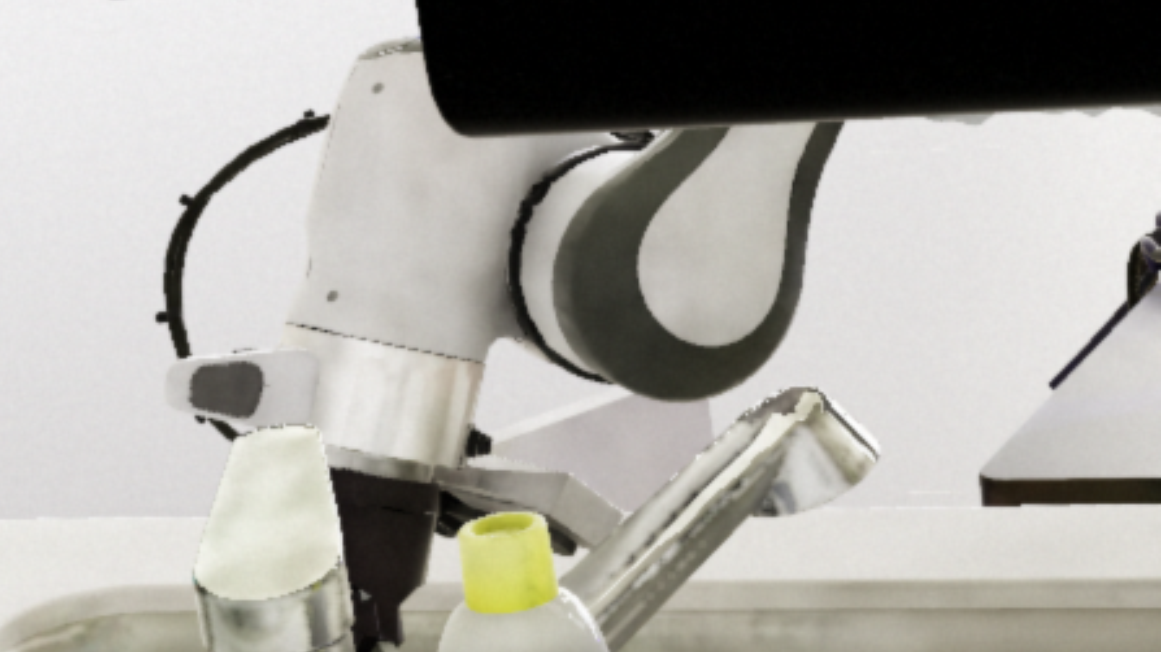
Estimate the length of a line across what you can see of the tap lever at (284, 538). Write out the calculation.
True span ≈ 5.3 cm
Edges: (197, 551), (342, 531)
Apparent span = √((342 − 197)² + (551 − 531)²) = 146 px
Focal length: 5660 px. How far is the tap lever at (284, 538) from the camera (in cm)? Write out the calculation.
Depth = focal length × true span ÷ apparent span = 5660 × 5.3 ÷ 146 = 205.5 cm
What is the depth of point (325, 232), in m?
2.367
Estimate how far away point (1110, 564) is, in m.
2.454
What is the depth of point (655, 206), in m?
2.297
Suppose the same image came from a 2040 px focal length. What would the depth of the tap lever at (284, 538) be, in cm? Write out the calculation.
Depth = focal length × true span ÷ apparent span = 2040 × 5.3 ÷ 146 = 74.1 cm
